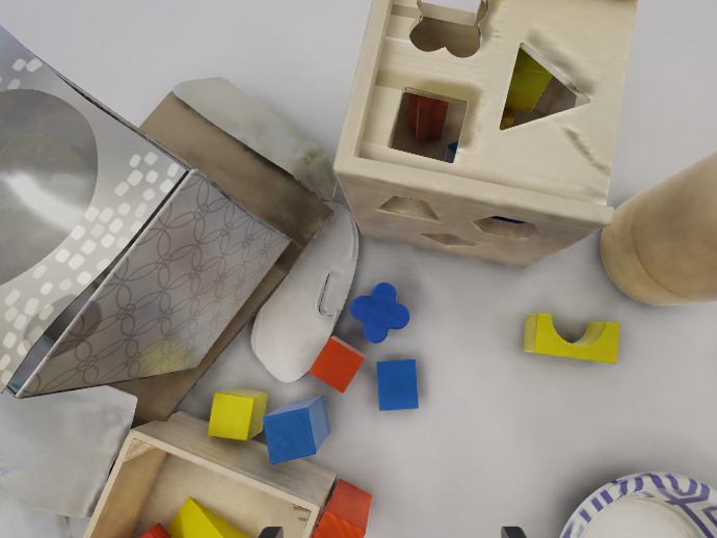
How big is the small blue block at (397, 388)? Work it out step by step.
Physical size ~ 3.6 cm
Edges: (396, 360), (399, 410)
Size in the image = sqrt((399 - 396)**2 + (410 - 360)**2) = 50 px
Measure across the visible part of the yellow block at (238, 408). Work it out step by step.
Physical size ~ 3.6 cm
Edges: (234, 439), (241, 389)
Size in the image = sqrt((241 - 234)**2 + (439 - 389)**2) = 50 px
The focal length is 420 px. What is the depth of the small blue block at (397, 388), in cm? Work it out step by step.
Depth = focal length * physical size / size in the image = 420 * 3.6 / 50 = 30.2 cm
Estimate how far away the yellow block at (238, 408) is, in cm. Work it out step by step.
Depth = focal length * physical size / size in the image = 420 * 3.6 / 50 = 30.2 cm
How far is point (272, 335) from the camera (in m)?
0.33
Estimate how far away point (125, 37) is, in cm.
36.9
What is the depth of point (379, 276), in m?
0.34
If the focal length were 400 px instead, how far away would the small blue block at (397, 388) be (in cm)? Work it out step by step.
Depth = focal length * physical size / size in the image = 400 * 3.6 / 50 = 28.8 cm
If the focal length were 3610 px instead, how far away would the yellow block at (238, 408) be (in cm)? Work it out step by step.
Depth = focal length * physical size / size in the image = 3610 * 3.6 / 50 = 259.9 cm
